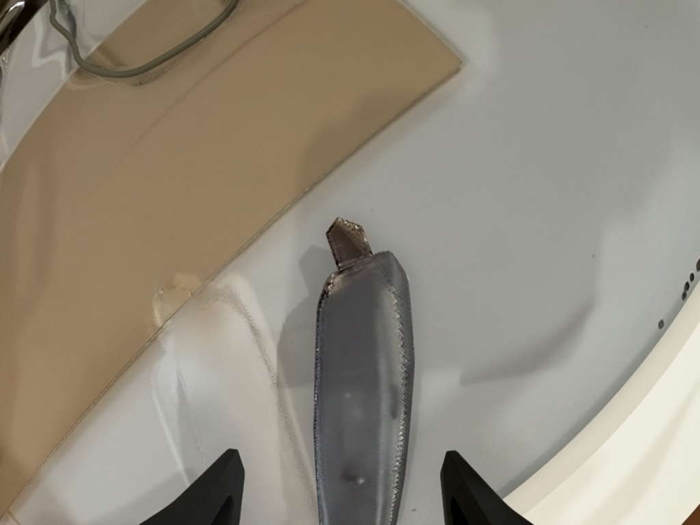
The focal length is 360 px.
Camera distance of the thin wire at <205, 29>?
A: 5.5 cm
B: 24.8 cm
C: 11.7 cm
C

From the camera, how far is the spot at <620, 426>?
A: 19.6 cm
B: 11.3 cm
B

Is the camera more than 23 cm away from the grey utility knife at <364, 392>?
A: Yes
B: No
B

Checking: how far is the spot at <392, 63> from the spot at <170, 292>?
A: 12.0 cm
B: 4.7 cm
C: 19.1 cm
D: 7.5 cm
A

